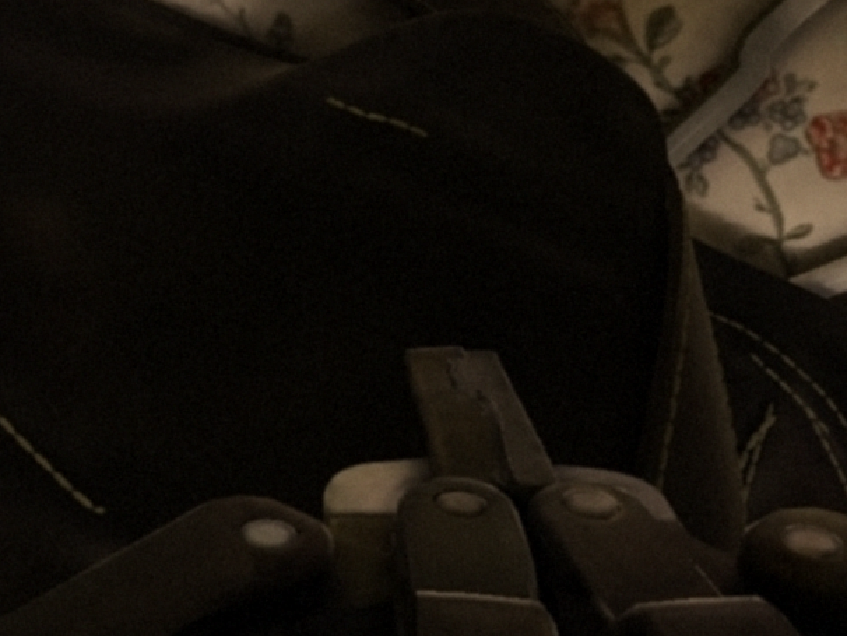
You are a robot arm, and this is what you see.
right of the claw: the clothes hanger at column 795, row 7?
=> yes
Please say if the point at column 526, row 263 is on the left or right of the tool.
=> right
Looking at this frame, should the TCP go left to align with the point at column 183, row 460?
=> yes
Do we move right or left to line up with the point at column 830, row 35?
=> right
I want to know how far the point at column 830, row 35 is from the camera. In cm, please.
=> 29.7cm
